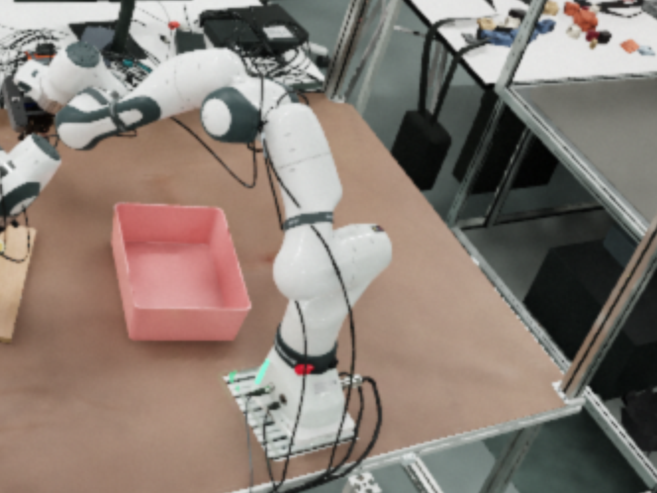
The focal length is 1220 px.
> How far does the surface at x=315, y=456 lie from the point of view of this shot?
2.4 metres
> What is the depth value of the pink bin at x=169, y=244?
2.7 metres
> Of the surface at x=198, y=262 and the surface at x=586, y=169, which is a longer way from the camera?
the surface at x=586, y=169
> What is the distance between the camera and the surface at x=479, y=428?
2.6 metres
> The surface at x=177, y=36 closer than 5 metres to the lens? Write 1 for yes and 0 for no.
1
